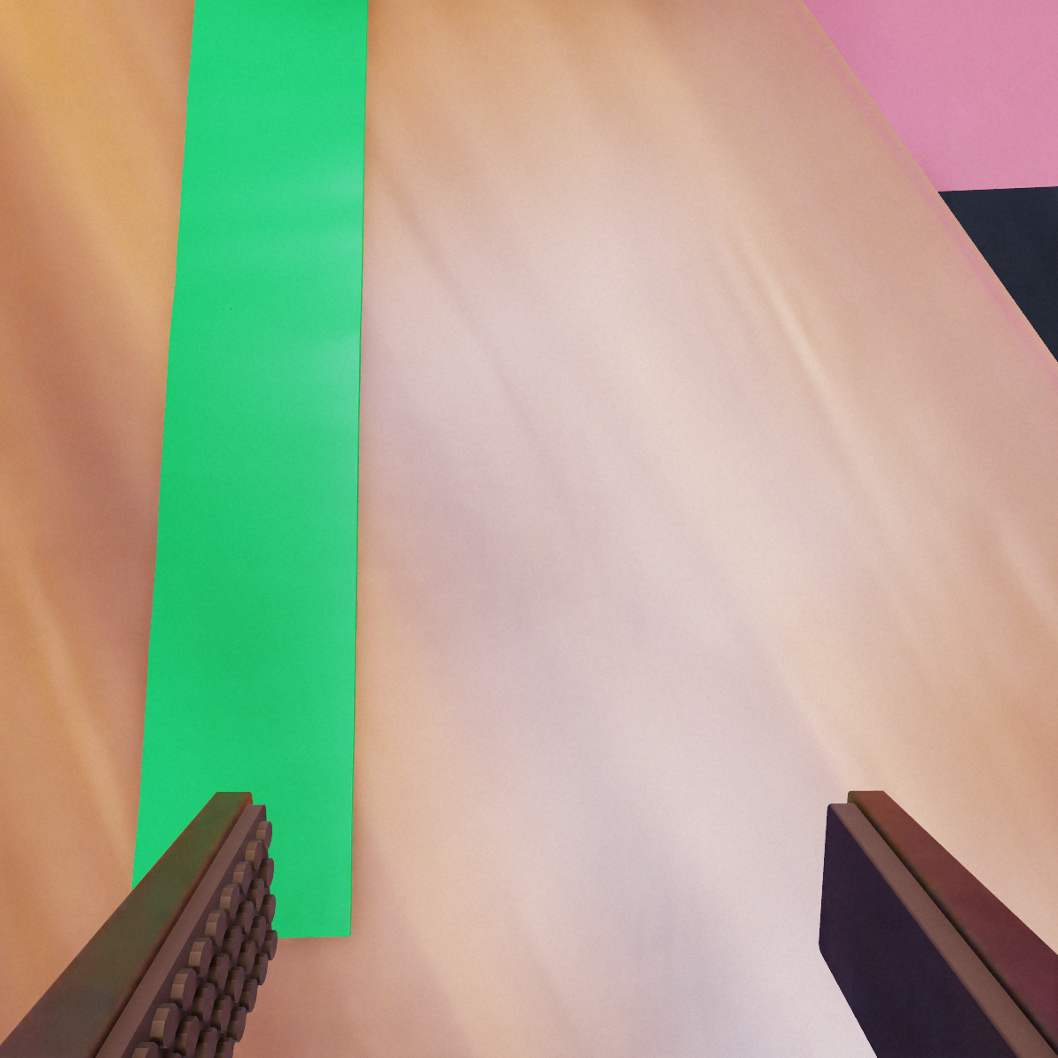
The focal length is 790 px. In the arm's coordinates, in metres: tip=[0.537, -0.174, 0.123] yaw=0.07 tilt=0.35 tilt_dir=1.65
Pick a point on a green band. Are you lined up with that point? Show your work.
Green band: pixel (275, 593)
Spot straight below the gripper: (530, 755)
Error right in the image ≈ -0.063 m
Error up in the image ≈ 0.037 m
Image right, in the arm's axes = (cos(yaw), sin(yaw)) = (cos(0.07), sin(0.07)) = (0.998, 0.070)
Image up, in the arm's axes = (-sin(yaw), cos(yaw)) = (-0.070, 0.998)
Move = error right · image right + error up · image up = -0.063 · (0.998, 0.070) + 0.037 · (-0.070, 0.998) = (-0.065, 0.033) m
Target = tip + move = (0.537, -0.174) + (-0.065, 0.033) = (0.472, -0.141) m
Distance to move = √((-0.065)² + 0.033²) = 0.073 m
Lined up (within 0.02 m)? 0.073 ≥ 0.02, so no
